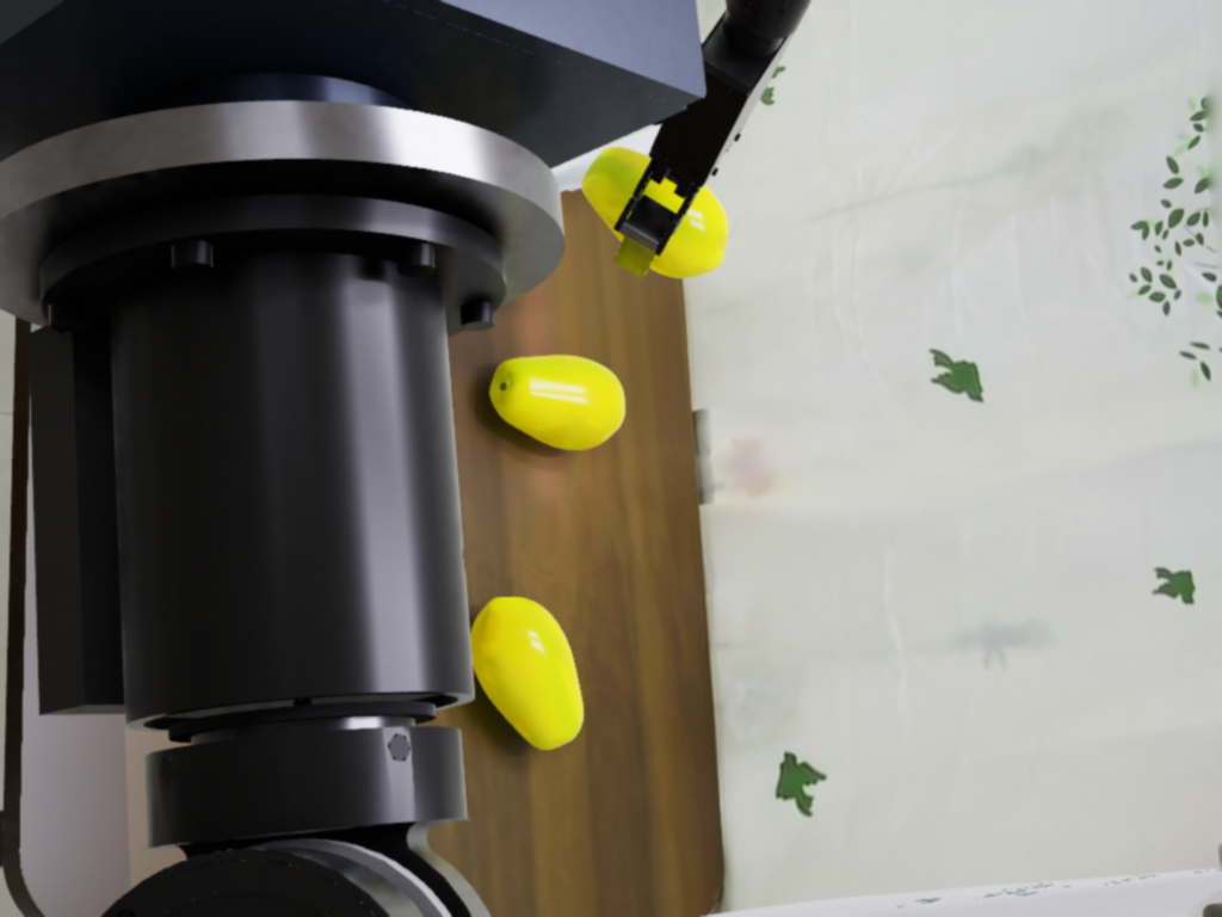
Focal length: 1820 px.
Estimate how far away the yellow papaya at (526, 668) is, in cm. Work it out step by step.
Actual size ≈ 11.1 cm
Edges: (492, 599), (564, 743)
Size in the image = √((564 − 492)² + (743 − 599)²) = 161 px
Distance = focal length × actual size / size in the image = 1820 × 11.1 / 161 = 125.5 cm
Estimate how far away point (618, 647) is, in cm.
136.7
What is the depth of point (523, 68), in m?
0.50
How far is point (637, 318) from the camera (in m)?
1.47
